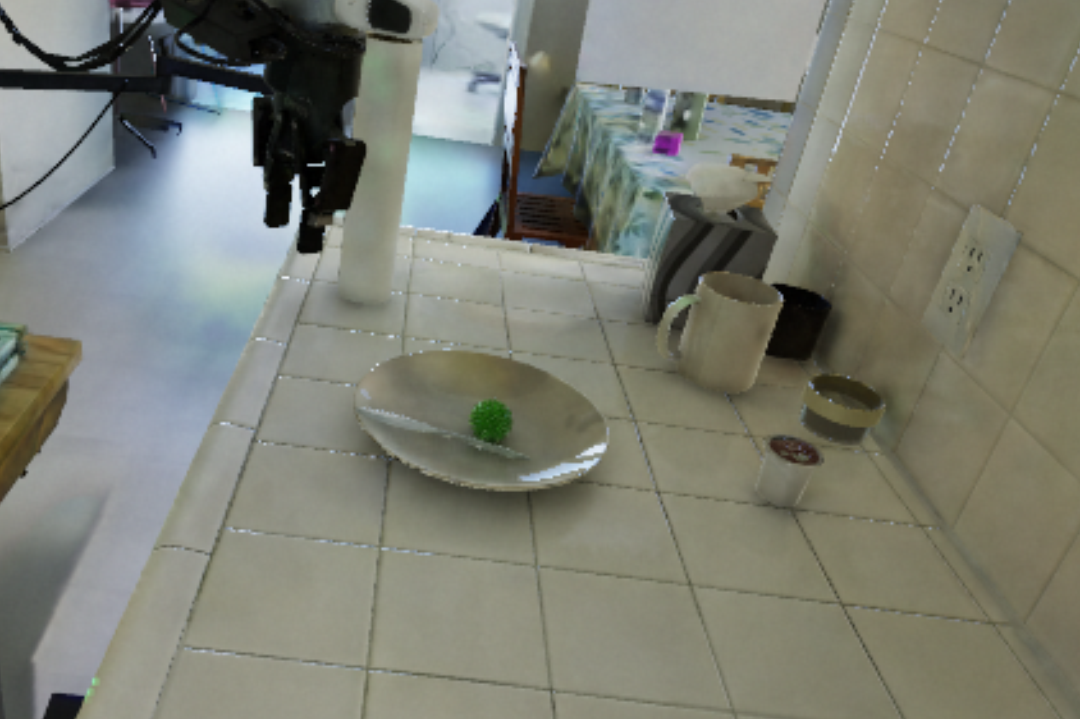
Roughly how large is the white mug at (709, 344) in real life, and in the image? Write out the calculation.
Actual size ≈ 12.5 cm
Opposite edges: (695, 383), (736, 274)
Apparent size = √((736 − 695)² + (383 − 274)²) = 116 px
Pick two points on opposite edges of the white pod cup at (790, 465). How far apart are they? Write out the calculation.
Actual size ≈ 5.8 cm
Opposite edges: (783, 506), (796, 437)
Apparent size = √((796 − 783)² + (506 − 437)²) = 70 px
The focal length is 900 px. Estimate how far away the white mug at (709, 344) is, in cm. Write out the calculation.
Distance from the camera = focal length × actual size ÷ apparent size = 900 × 12.5 ÷ 116 = 97.0 cm
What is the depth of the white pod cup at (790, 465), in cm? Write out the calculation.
Distance from the camera = focal length × actual size ÷ apparent size = 900 × 5.8 ÷ 70 = 74.6 cm
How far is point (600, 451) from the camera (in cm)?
73.4
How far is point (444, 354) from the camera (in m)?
0.848
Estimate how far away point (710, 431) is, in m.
0.846
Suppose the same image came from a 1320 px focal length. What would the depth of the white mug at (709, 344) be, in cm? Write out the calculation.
Distance from the camera = focal length × actual size ÷ apparent size = 1320 × 12.5 ÷ 116 = 142.2 cm
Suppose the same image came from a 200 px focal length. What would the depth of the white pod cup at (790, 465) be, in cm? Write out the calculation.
Distance from the camera = focal length × actual size ÷ apparent size = 200 × 5.8 ÷ 70 = 16.6 cm
